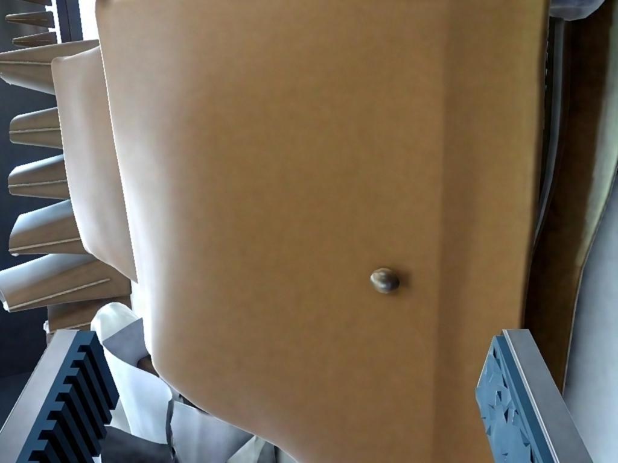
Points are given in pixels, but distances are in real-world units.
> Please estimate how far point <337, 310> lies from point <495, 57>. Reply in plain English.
I get 11.6 cm.
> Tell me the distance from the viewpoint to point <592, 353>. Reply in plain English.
It's 21.4 cm away.
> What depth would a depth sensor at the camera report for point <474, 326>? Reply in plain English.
It's 18.3 cm away.
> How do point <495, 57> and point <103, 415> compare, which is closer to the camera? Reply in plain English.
Point <103, 415>.
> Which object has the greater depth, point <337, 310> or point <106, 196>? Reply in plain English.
Probably point <106, 196>.
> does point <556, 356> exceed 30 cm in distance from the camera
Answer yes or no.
No.
